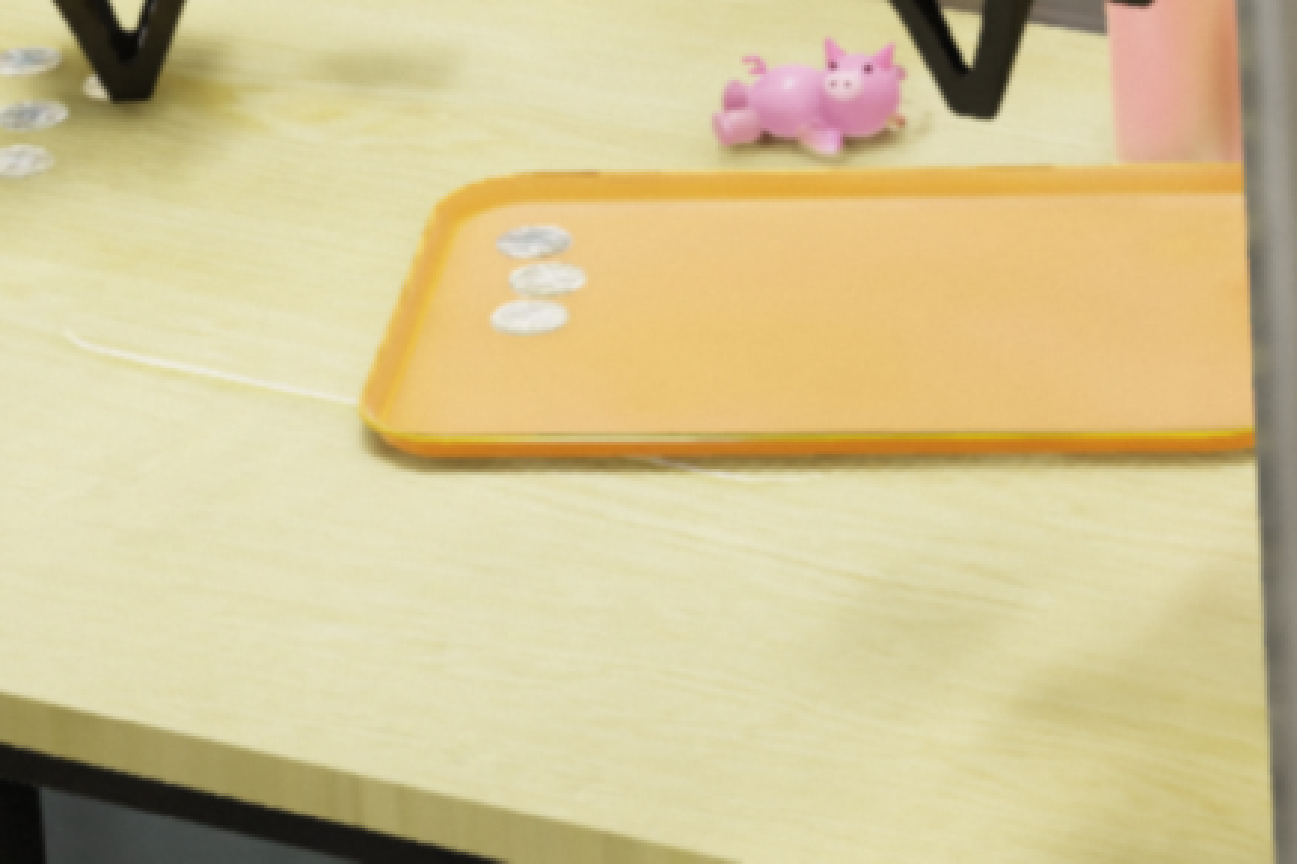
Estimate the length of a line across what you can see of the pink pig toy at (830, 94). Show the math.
True span: about 6.3 cm
Edge pixels: (725, 86), (901, 101)
Apparent span = sqrt((901 - 725)^2 + (101 - 86)^2) = 177 px
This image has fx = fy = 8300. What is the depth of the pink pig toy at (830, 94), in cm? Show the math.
Distance = focal length * true span / apparent span = 8300 * 6.3 / 177 = 295.4 cm
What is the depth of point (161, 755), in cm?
243.2
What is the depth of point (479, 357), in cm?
266.5
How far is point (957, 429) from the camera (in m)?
2.584
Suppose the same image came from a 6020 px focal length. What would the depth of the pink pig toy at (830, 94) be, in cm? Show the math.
Distance = focal length * true span / apparent span = 6020 * 6.3 / 177 = 214.3 cm
